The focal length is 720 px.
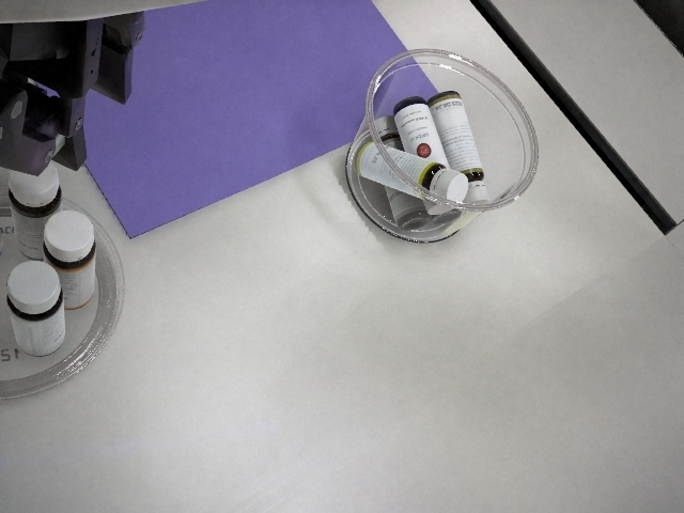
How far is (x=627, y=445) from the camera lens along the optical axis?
0.48 m

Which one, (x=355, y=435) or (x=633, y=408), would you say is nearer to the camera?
(x=355, y=435)

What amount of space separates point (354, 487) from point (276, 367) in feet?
0.27

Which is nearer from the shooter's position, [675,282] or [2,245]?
[2,245]

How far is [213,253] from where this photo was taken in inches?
17.30

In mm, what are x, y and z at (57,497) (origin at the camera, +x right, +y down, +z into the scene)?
(-142, 120, 360)

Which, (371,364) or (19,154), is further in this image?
(371,364)

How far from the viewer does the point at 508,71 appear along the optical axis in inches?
23.07

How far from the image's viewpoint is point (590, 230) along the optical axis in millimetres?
544

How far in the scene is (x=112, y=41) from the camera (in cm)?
28.1

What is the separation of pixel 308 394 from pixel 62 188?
189 millimetres

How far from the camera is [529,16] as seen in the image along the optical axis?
2.039 ft

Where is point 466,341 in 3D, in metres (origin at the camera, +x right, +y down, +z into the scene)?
(0.081, 0.055, 0.471)

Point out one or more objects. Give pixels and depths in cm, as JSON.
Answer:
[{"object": "white bottle", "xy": [457, 124], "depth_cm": 47.5}, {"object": "clear cup", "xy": [373, 174], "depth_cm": 44.9}]

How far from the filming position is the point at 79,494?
1.192 ft

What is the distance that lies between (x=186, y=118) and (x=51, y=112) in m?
0.22

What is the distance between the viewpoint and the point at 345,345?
17.42 inches

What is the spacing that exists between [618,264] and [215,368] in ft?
1.02
